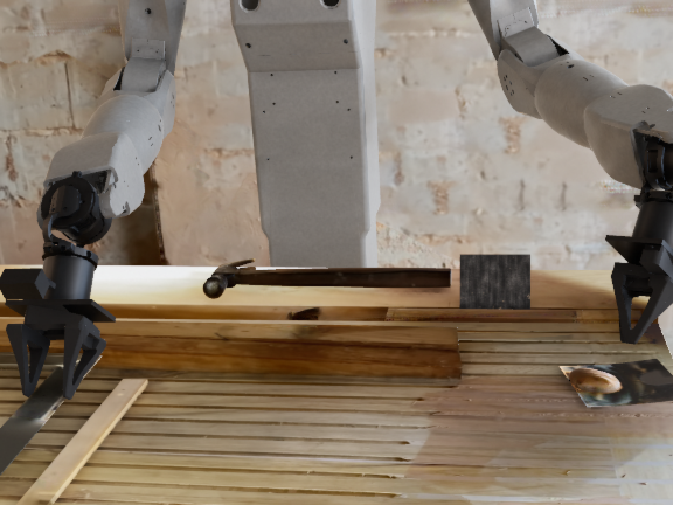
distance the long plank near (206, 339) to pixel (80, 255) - 7.3 inches
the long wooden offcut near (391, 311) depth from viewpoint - 47.2 inches
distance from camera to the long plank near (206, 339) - 43.2 inches
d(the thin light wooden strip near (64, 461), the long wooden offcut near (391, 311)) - 18.9 inches
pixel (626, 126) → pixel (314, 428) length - 19.5 inches
